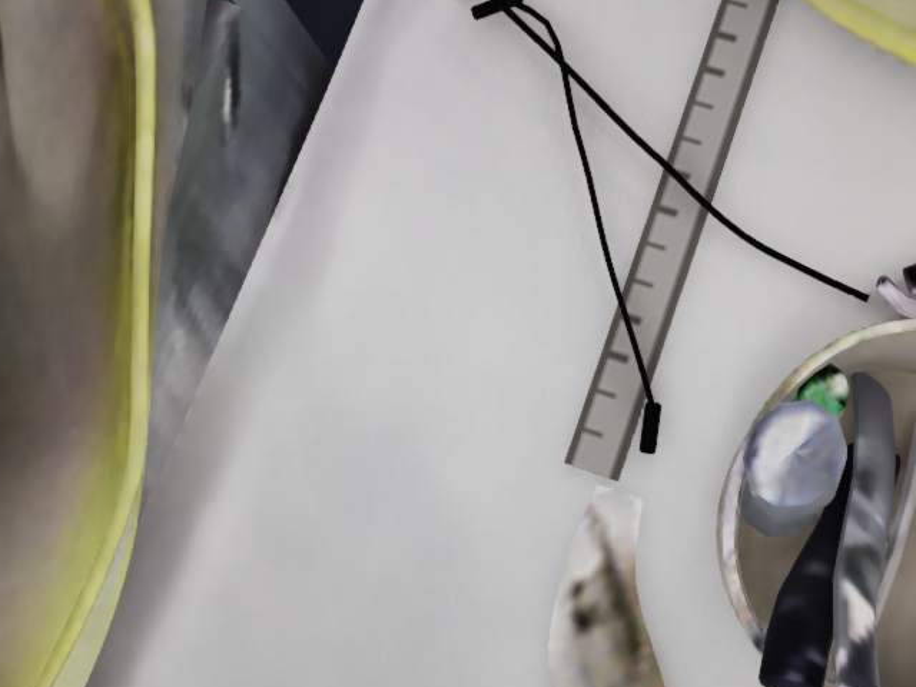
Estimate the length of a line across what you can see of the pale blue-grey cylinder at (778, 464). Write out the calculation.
Real size ~ 2.2 cm
Opposite edges: (744, 453), (838, 484)
Size in pixels = sqrt((838 - 744)**2 + (484 - 453)**2) = 99 px
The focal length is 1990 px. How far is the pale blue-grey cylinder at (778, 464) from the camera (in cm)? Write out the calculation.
Depth = focal length * real size / size in pixels = 1990 * 2.2 / 99 = 44.2 cm
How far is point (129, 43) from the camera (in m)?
0.469
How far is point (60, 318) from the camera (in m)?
0.448
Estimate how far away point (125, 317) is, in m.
0.457
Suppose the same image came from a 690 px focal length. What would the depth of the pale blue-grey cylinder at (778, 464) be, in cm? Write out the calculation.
Depth = focal length * real size / size in pixels = 690 * 2.2 / 99 = 15.3 cm
